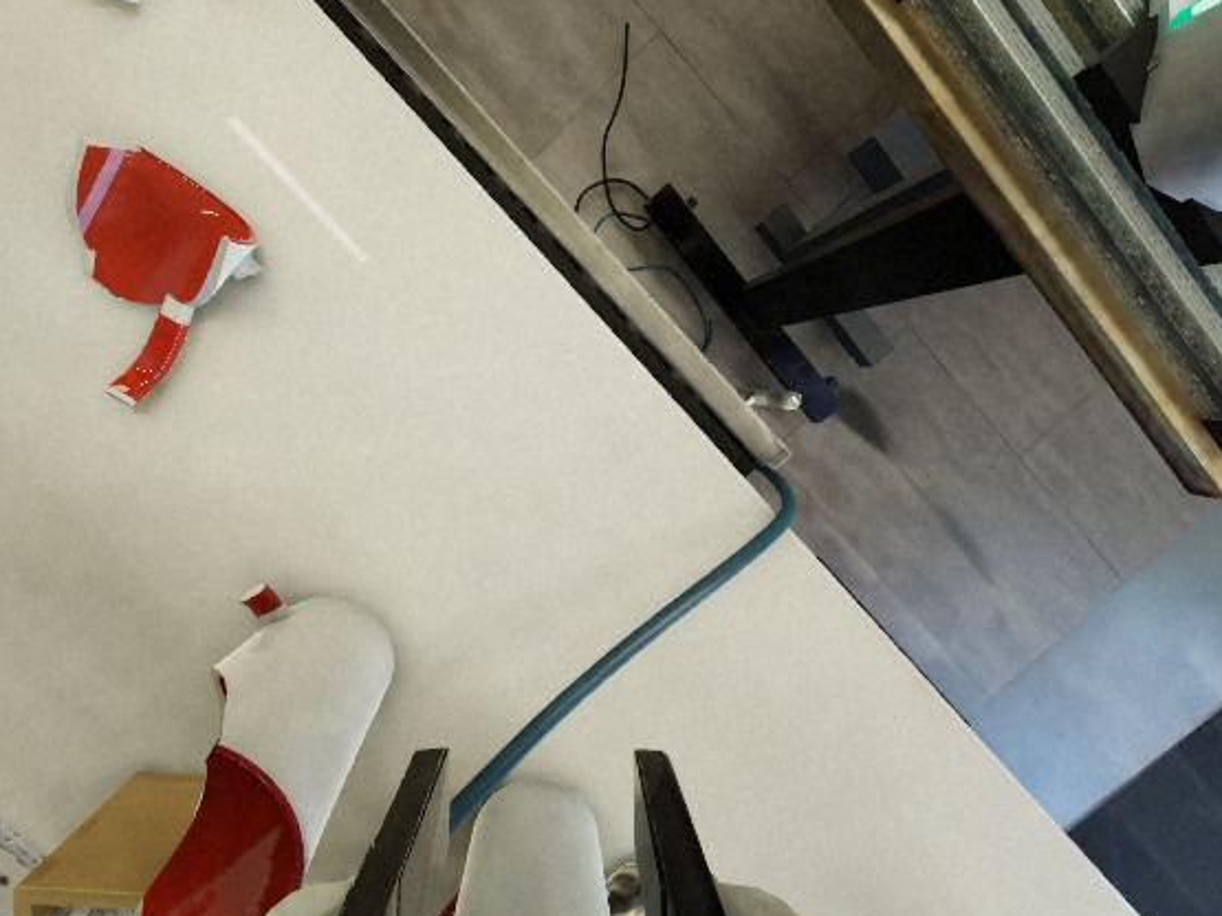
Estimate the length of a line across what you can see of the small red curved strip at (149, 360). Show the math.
Physical size: about 5.8 cm
Endpoints: (122, 402), (185, 306)
Size in pixels = sqrt((185 - 122)^2 + (402 - 306)^2) = 115 px
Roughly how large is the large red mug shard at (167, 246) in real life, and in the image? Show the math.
Physical size: about 8.2 cm
Endpoints: (68, 180), (221, 283)
Size in pixels = sqrt((221 - 68)^2 + (283 - 180)^2) = 184 px
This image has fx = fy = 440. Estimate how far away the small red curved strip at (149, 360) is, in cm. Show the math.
Distance = focal length * physical size / size in pixels = 440 * 5.8 / 115 = 22.2 cm
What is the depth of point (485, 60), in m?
1.043
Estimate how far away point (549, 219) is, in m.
0.295
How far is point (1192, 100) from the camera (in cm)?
28.4
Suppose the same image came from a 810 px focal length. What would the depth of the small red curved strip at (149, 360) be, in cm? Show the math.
Distance = focal length * physical size / size in pixels = 810 * 5.8 / 115 = 40.9 cm
